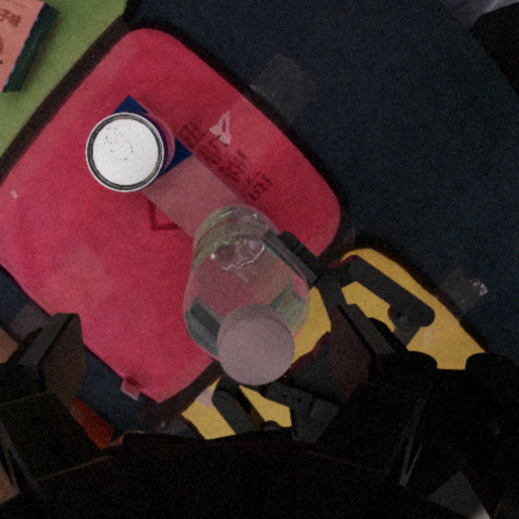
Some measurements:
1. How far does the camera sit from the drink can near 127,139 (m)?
0.310m.
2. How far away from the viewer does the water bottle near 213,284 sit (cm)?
23.4cm.
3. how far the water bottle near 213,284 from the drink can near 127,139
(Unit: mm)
122mm.
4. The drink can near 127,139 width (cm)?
5.2cm.
